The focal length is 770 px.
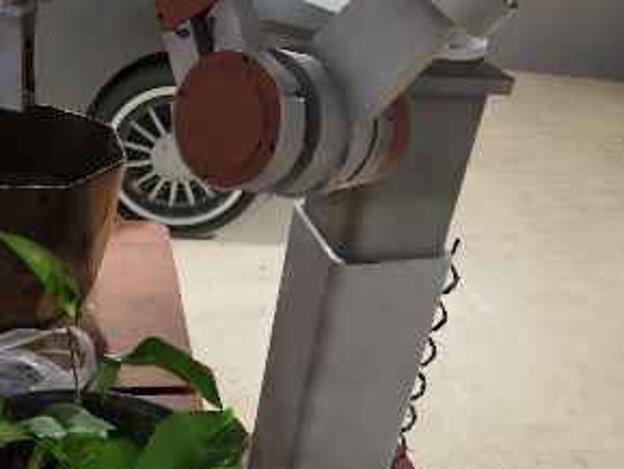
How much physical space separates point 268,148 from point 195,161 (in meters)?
0.048

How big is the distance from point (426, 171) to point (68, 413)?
47.8 centimetres

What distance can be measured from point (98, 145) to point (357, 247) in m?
0.269

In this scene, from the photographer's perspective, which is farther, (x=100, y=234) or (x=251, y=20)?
(x=100, y=234)

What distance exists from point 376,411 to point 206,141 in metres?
0.575

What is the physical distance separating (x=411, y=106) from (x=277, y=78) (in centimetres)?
36.2

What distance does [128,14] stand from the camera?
7.109ft

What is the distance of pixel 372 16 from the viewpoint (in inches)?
16.10

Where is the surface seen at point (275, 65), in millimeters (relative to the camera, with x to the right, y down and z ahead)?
(-18, -84, 384)

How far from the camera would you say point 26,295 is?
2.019ft

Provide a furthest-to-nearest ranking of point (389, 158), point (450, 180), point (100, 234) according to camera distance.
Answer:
point (450, 180), point (100, 234), point (389, 158)

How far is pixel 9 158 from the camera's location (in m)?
0.709

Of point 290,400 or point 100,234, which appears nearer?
point 100,234

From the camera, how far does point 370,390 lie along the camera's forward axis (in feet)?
2.874

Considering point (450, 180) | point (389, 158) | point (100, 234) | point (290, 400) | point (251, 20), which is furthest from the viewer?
point (290, 400)

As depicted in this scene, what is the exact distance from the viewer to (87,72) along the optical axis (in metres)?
2.227

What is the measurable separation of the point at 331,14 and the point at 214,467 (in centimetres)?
217.9

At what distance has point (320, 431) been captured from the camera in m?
0.881

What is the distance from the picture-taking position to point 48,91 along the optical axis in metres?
2.230

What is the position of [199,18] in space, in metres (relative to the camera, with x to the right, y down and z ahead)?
(-0.059, -0.114, 0.408)

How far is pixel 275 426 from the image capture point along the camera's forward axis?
0.946 m

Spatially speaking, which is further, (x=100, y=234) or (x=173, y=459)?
(x=100, y=234)

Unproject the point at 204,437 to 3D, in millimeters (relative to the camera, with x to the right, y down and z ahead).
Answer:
(-48, 90, 342)
